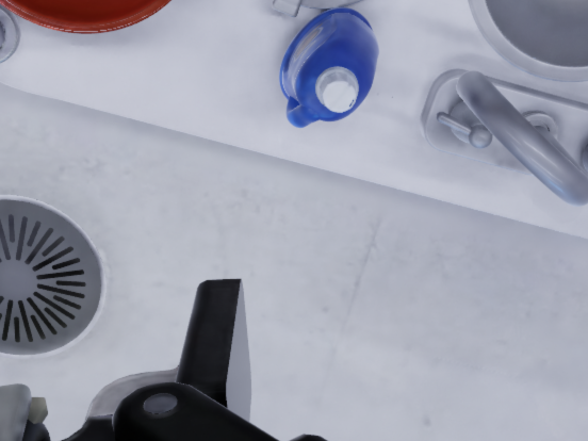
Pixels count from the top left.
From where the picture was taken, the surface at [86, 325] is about 1.226m away.
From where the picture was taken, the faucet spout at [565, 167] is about 0.517m away.
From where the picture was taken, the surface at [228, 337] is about 0.134m away.
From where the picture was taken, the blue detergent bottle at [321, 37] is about 0.581m away.
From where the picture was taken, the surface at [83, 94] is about 0.663m away.
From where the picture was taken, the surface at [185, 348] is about 0.132m away.
